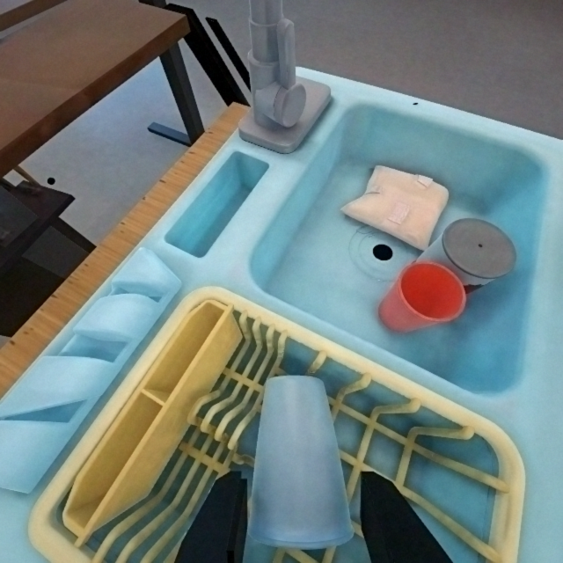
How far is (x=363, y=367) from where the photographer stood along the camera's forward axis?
130mm

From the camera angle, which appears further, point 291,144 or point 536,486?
point 291,144

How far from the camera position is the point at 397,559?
8.1cm

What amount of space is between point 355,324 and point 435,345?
2.43 inches

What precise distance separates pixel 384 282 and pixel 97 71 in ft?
1.15

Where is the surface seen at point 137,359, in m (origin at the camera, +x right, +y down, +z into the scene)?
(-0.079, 0.043, 0.139)

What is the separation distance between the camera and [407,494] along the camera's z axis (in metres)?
0.15

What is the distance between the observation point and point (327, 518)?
111 mm

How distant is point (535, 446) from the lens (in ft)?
0.40

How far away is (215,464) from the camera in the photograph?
0.482 feet

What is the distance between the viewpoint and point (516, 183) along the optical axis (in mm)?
216

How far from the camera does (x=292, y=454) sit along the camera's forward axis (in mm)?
122

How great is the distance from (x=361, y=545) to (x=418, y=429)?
7.3cm

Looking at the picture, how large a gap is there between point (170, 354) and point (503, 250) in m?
0.21

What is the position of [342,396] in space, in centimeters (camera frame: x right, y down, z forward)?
(4.1, 7.7, 17.1)

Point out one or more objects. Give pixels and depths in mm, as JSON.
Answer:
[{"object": "orange-red cup", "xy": [439, 299], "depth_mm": 178}, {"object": "cloth pouch", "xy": [383, 207], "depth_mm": 230}, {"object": "yellow dish rack", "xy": [142, 451], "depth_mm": 118}, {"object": "blue cup", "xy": [291, 413], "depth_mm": 133}]

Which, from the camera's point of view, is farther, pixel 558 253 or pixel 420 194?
pixel 420 194

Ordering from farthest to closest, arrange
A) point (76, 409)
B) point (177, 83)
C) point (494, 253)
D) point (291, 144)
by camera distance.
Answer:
point (177, 83), point (291, 144), point (494, 253), point (76, 409)
